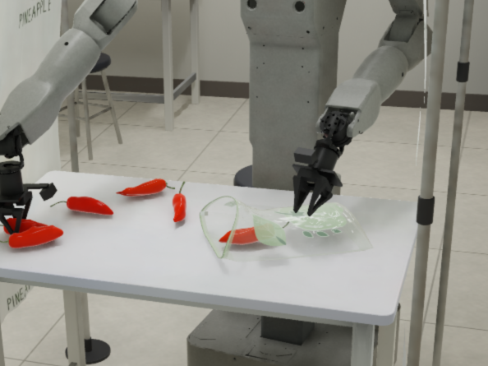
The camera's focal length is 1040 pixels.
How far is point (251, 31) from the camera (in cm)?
257.1
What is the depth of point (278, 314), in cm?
217.6
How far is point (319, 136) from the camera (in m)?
2.64
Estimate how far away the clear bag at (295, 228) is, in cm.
235.1
